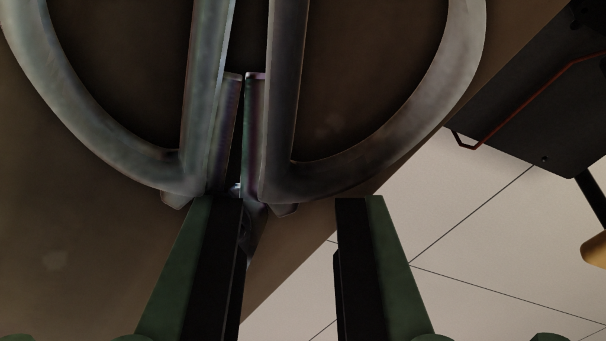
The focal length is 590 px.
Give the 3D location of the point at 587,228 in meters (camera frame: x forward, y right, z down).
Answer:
(1.465, 0.712, 0.146)

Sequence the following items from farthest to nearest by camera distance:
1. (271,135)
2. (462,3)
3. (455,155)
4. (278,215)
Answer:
(455,155), (278,215), (271,135), (462,3)

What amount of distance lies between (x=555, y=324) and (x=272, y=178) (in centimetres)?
198.0

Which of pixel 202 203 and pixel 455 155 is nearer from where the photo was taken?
pixel 202 203

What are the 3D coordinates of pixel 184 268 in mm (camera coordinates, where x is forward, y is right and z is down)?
(123, -25, 21)

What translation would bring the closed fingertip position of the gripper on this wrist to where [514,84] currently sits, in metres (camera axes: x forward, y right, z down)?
(0.469, 0.228, -0.107)

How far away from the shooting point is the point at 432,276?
1.638 metres

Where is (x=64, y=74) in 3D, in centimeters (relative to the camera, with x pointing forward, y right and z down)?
(11.6, -4.7, -1.9)

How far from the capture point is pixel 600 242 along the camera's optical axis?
0.703 metres

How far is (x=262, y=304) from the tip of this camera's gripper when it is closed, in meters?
1.659

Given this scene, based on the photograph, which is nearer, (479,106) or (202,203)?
(202,203)

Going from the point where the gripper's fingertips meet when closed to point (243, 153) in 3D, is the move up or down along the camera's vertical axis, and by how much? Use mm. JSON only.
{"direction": "up", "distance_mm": 21}

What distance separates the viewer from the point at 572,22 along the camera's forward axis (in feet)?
1.876

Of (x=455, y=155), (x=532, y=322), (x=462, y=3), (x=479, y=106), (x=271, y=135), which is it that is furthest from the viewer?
(x=532, y=322)

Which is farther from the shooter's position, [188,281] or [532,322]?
[532,322]

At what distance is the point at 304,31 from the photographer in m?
0.109

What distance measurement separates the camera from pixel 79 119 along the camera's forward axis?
0.404 feet

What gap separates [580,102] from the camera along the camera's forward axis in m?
0.640

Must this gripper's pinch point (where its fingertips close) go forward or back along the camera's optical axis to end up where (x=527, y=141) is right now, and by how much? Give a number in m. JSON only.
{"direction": "forward", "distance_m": 0.535}

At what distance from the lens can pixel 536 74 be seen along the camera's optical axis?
2.001 feet

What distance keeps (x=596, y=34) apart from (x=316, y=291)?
1.254 metres

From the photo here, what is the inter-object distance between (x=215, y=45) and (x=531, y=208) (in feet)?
4.643

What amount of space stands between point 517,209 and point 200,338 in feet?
4.602

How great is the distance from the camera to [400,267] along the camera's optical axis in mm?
123

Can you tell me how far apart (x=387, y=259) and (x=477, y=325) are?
74.58 inches

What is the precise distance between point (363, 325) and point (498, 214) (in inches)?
54.61

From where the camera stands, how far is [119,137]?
131 mm
